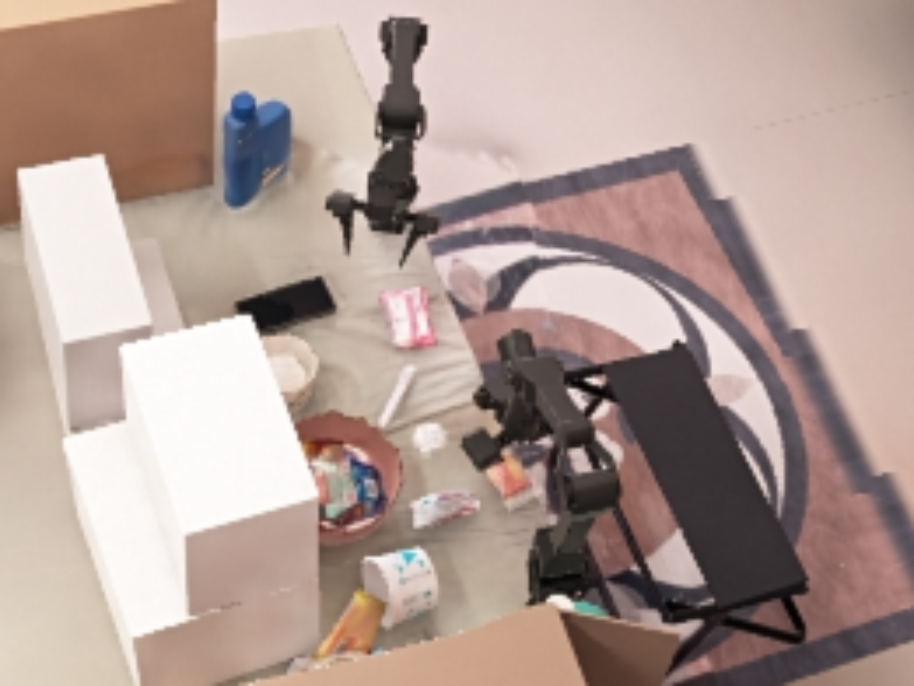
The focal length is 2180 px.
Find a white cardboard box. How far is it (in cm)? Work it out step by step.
Pixel: (183, 428)
Endpoints: (180, 333), (265, 594)
Size in pixels = sqrt((265 - 180)^2 + (594 - 333)^2) = 274 px
Physical size: about 38.5 cm
Depth = focal length * physical size / size in pixels = 2180 * 38.5 / 274 = 306.3 cm
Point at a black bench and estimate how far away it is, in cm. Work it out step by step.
Pixel: (751, 568)
Endpoints: (643, 354), (738, 629)
Size in pixels = sqrt((738 - 643)^2 + (629 - 354)^2) = 291 px
Physical size: about 51.1 cm
Depth = focal length * physical size / size in pixels = 2180 * 51.1 / 291 = 382.8 cm
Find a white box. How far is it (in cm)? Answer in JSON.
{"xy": [85, 341], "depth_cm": 312.5}
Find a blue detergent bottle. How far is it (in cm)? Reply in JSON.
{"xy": [246, 131], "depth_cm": 368.8}
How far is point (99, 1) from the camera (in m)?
3.479
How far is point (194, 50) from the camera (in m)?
3.599
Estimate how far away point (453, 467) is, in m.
3.523
